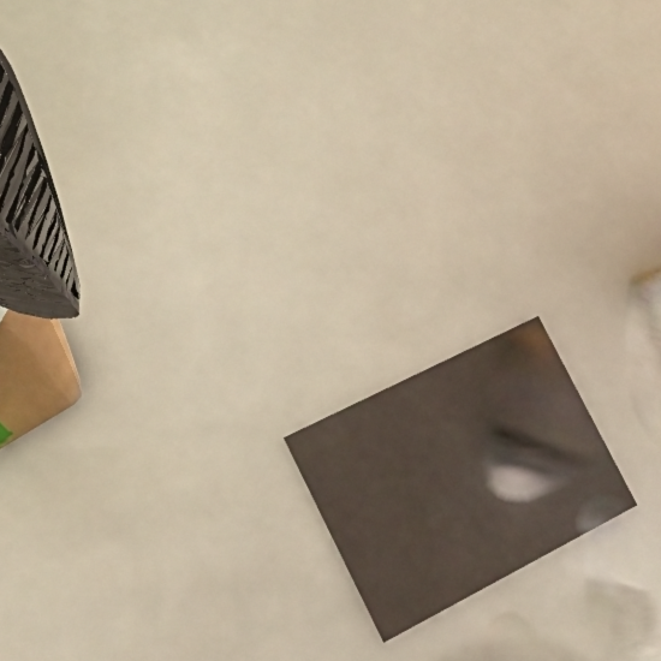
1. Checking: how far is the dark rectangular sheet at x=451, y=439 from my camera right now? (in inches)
13 inches
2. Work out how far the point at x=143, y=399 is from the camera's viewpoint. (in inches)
13 inches
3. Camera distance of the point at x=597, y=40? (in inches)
16 inches
